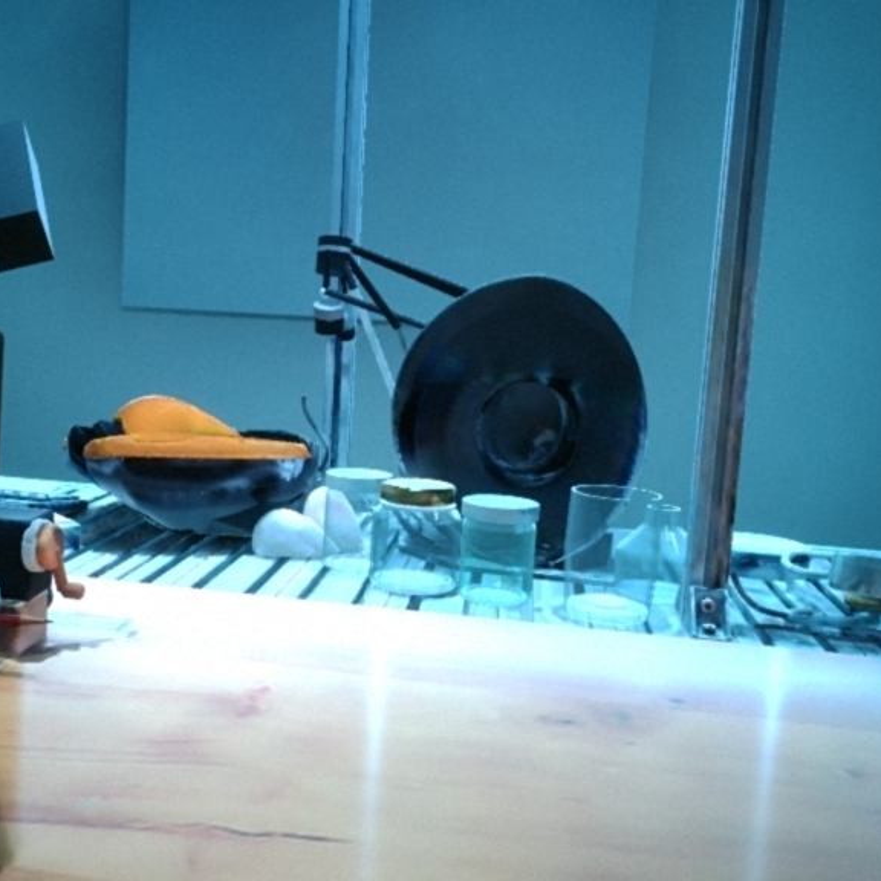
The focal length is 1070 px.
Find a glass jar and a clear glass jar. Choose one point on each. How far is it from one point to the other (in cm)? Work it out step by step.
Glass jar: pixel (396, 548), depth: about 88.4 cm
Clear glass jar: pixel (627, 552), depth: about 81.5 cm
Gap across the image: about 17.2 cm
Depth gap = 88.4 - 81.5 = 6.9 cm
Total distance = sqrt(gap across the image^2 + depth gap^2) = sqrt(17.2^2 + 6.9^2) = 18.5 cm
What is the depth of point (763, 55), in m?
0.788
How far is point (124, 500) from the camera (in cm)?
103.2
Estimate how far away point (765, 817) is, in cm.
50.7
